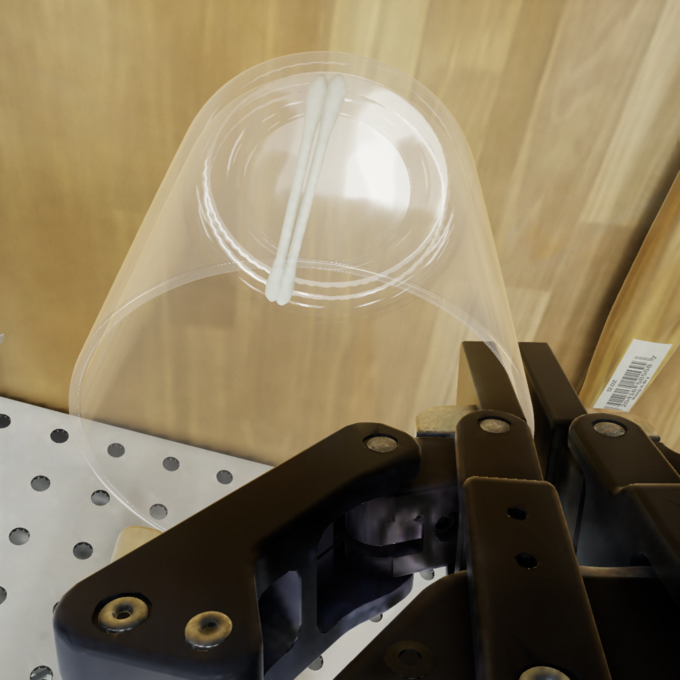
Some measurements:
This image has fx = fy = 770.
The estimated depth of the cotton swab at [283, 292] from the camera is 23 cm.
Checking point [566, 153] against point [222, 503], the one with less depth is point [222, 503].
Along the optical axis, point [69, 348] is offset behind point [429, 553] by 21 cm.
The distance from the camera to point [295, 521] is 10 cm.
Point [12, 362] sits 34 cm from the camera.
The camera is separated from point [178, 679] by 8 cm.
